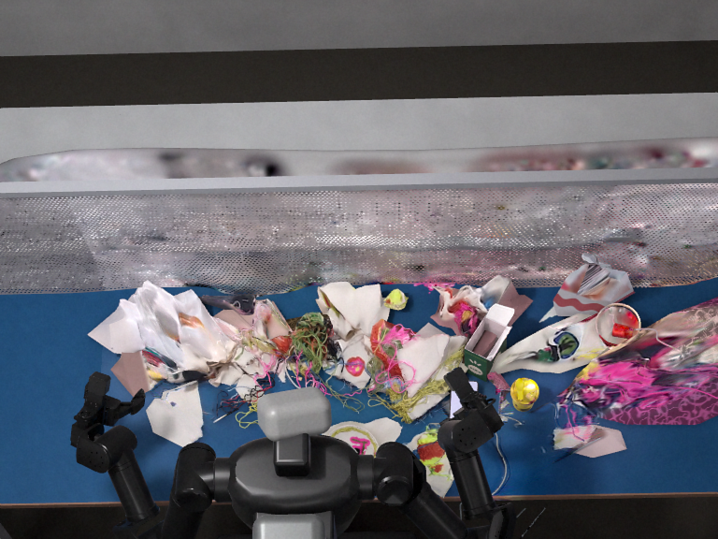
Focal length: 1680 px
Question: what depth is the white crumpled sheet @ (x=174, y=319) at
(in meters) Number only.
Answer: 4.49

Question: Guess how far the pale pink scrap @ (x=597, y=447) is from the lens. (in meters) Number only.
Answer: 4.42

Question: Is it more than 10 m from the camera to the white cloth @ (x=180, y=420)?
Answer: No.

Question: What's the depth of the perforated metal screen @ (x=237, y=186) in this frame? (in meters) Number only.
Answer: 4.07

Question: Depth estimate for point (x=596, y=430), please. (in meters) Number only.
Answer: 4.44

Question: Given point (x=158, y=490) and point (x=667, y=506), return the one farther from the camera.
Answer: point (x=667, y=506)

